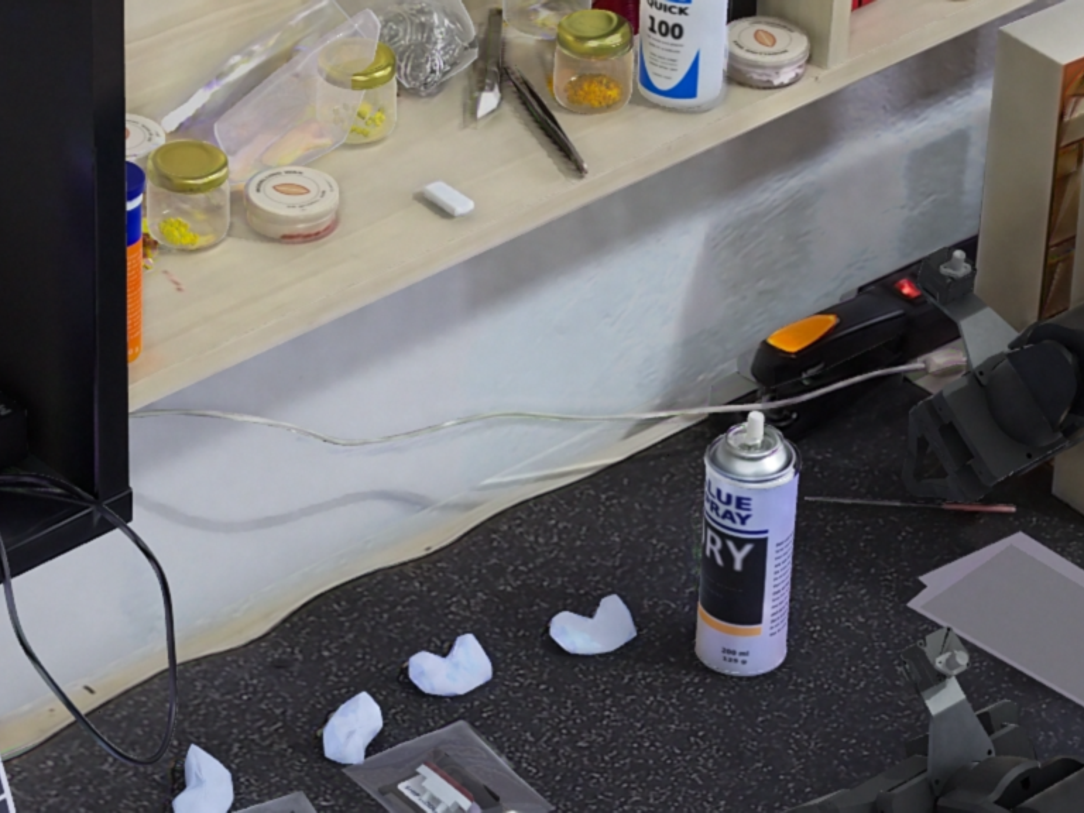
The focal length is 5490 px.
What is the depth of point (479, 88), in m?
3.128
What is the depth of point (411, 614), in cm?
327.0
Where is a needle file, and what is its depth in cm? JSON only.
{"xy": [956, 504], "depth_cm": 338.5}
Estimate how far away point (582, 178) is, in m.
3.052
